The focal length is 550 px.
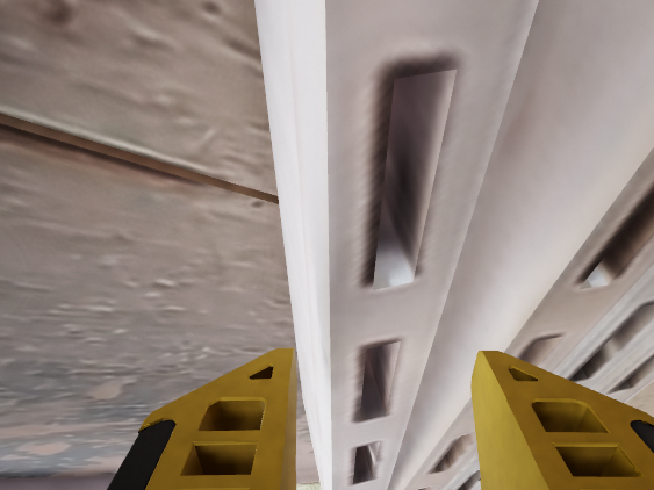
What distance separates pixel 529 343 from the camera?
133 millimetres

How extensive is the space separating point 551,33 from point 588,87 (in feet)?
0.049

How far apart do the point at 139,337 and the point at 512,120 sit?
7.32 inches

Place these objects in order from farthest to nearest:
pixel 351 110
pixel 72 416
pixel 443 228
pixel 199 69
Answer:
1. pixel 72 416
2. pixel 199 69
3. pixel 443 228
4. pixel 351 110

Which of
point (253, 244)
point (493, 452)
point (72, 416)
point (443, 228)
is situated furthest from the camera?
point (72, 416)

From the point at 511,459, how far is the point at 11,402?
0.803 feet

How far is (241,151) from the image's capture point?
17.0 centimetres

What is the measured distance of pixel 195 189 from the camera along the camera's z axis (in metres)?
0.178

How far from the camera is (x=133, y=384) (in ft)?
0.896

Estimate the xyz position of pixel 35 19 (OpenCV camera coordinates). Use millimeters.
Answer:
(-67, -52, 125)

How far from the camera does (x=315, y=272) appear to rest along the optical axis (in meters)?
0.110

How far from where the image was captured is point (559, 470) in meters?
0.084

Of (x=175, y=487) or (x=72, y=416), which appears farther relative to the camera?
(x=72, y=416)

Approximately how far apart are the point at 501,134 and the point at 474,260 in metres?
0.035

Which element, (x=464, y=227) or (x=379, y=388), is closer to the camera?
(x=464, y=227)

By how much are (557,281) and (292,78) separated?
0.217 ft

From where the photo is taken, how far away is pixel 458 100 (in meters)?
0.065

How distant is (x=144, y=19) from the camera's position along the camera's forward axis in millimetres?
130

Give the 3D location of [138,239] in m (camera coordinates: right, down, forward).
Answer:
(-0.066, -0.002, 0.191)

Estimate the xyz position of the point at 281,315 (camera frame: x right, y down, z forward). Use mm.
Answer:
(-21, 32, 253)

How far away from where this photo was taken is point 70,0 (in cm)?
12.3

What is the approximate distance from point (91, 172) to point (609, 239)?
0.456 feet

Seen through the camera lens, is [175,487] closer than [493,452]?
Yes
